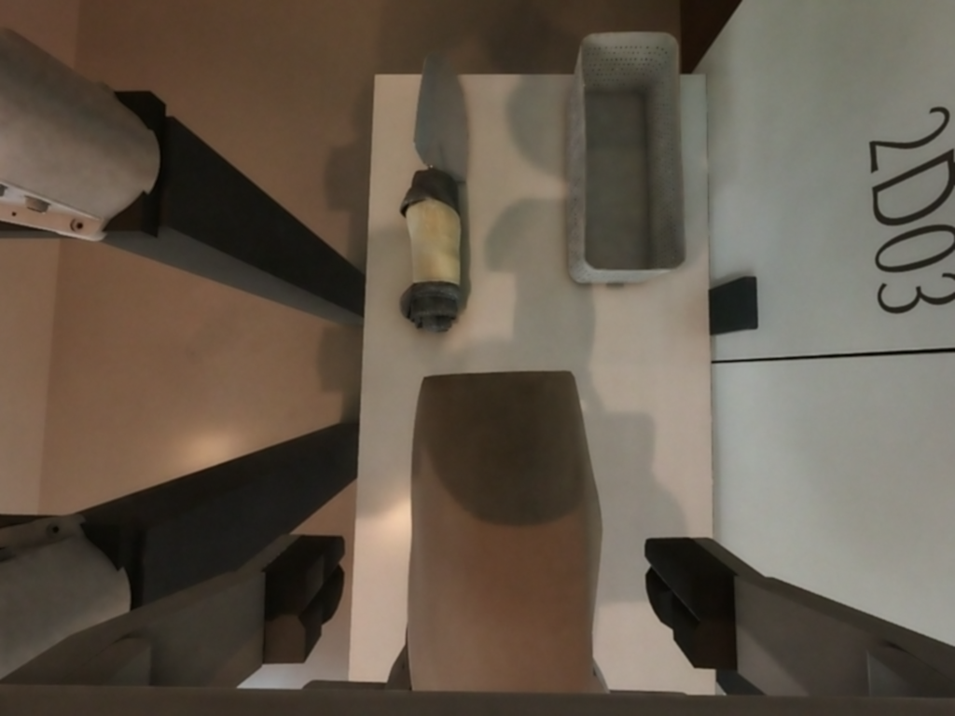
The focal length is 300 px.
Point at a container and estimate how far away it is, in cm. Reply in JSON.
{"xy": [640, 167], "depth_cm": 35.6}
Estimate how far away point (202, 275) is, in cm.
56.0
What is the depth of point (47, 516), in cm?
35.0
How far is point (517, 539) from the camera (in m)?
0.076
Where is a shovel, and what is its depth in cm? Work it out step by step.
Pixel: (445, 93)
Edges: (427, 330), (439, 51)
Size in the image = sqrt((439 - 427)**2 + (330 - 51)**2) = 279 px
True size ~ 31.5 cm
Depth = focal length * true size / size in the image = 300 * 31.5 / 279 = 33.9 cm
